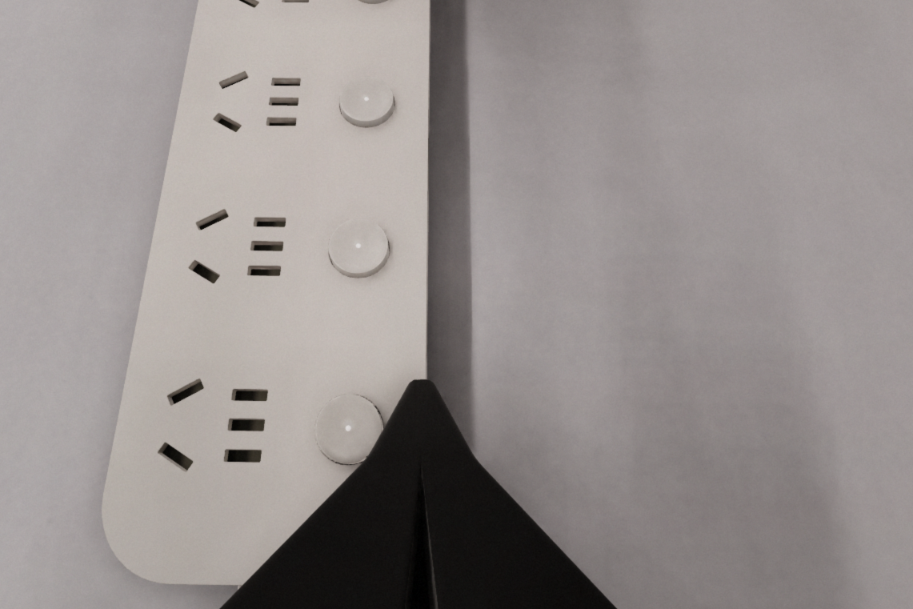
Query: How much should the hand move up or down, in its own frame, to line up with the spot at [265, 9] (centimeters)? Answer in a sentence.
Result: The up/down offset of the spot at [265, 9] from the tool axis, in the gripper frame, is 6.6 cm up.
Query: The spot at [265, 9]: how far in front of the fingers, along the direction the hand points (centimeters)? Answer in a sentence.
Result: Counting only the direction the gripper points, the spot at [265, 9] is ahead of the jaw tips by 9.1 cm.
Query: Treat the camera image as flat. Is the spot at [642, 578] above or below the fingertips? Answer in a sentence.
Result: The spot at [642, 578] appears below the fingertips in the camera image.
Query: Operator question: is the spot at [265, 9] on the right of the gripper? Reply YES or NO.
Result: NO
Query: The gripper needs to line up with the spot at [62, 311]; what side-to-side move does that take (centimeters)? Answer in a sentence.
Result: The arm's lateral step to align the jaws with the spot at [62, 311] is 10.4 cm left.
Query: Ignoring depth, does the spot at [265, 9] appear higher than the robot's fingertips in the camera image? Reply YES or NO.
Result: YES.
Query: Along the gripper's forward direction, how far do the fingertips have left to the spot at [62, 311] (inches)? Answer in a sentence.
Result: The spot at [62, 311] lies ahead of the gripper tips, along the gripper axis, by 1.9 in.
